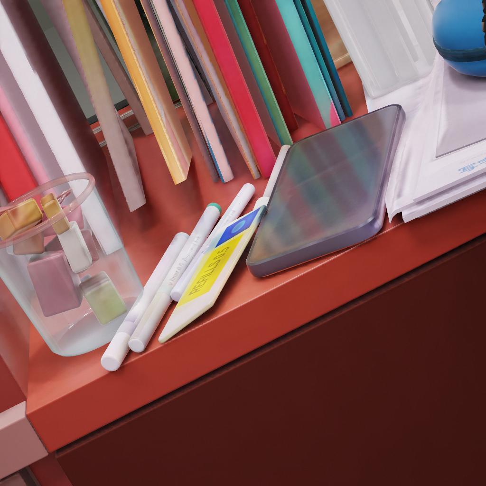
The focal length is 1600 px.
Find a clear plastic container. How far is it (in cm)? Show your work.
Pixel: (79, 270)
Endpoints: (10, 292), (121, 242)
Apparent span = √((121 - 10)² + (292 - 242)²) = 122 px
True span ≈ 6.2 cm
Distance = focal length × true span / apparent span = 1600 × 6.2 / 122 = 81.3 cm
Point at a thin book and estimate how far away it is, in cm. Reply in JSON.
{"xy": [160, 39], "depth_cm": 93.4}
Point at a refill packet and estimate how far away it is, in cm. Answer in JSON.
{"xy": [240, 229], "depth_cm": 84.6}
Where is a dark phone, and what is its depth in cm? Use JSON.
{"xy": [348, 209], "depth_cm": 80.2}
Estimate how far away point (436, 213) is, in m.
0.783
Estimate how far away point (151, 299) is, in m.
0.830
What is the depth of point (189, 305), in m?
0.800
